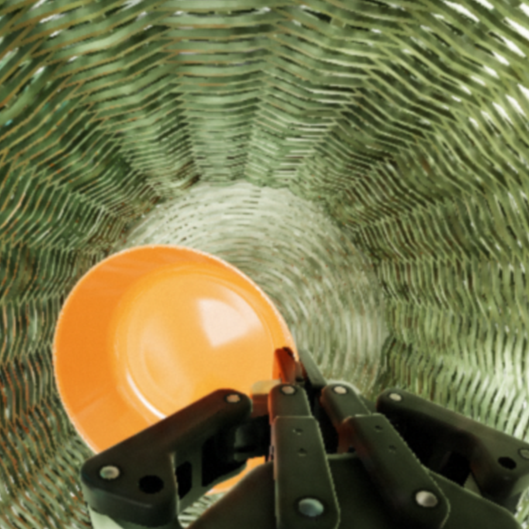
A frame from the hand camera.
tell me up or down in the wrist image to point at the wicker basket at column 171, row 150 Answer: up
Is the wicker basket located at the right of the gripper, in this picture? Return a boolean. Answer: false
